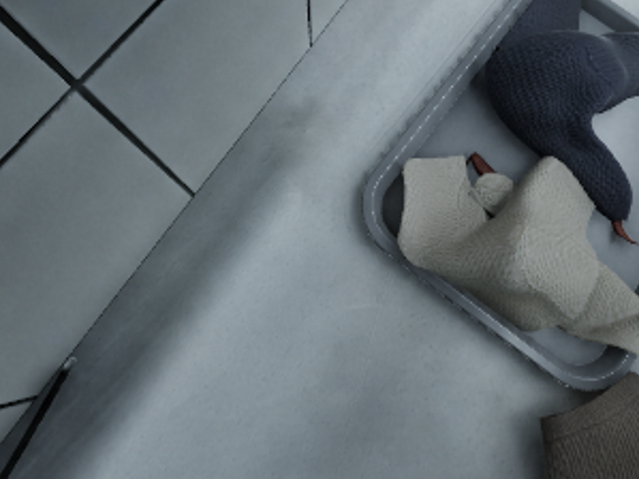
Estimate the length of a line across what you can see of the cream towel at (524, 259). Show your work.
Real span ≈ 17.0 cm
Edges: (510, 322), (548, 156)
Apparent span = √((548 − 510)² + (322 − 156)²) = 170 px
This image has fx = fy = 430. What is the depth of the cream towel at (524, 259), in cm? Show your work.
Distance = focal length × real span / apparent span = 430 × 17.0 / 170 = 43.0 cm
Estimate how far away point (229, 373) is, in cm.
37.6
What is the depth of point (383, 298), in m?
0.410
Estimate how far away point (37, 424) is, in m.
0.344
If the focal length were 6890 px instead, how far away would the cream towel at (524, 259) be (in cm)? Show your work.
Distance = focal length × real span / apparent span = 6890 × 17.0 / 170 = 689.0 cm
